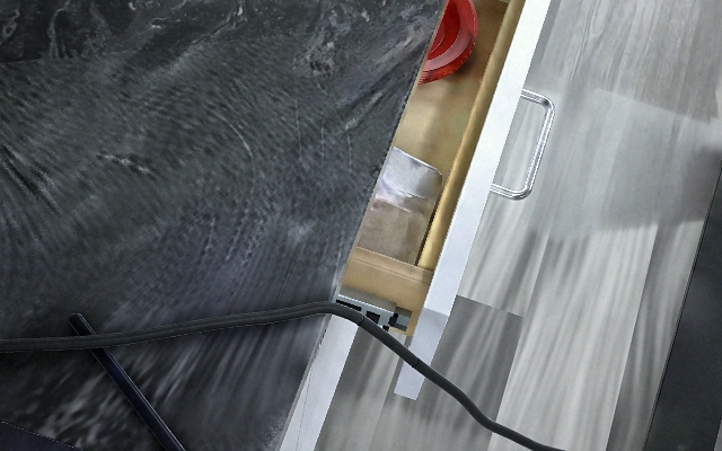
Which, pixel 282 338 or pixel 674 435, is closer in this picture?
pixel 282 338

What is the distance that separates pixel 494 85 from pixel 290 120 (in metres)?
0.204

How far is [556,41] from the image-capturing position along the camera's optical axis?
2054 mm

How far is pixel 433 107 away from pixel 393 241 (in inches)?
6.11

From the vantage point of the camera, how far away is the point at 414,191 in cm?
102.2

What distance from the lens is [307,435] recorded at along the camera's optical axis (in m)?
1.302

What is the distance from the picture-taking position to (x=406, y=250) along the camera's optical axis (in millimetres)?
979

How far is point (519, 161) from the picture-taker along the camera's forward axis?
6.328 ft

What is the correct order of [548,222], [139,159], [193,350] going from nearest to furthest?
[193,350] → [139,159] → [548,222]

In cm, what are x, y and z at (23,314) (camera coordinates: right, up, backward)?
(-21.0, -5.5, -78.7)

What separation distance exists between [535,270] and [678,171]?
302 mm

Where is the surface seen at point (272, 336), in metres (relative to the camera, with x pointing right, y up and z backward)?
(-0.056, -0.070, -0.798)

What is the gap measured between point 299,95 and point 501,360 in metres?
0.944

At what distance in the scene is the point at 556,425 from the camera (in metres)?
1.721

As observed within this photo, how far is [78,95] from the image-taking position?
871mm

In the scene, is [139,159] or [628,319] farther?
[628,319]

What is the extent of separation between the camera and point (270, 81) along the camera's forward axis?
0.895 meters
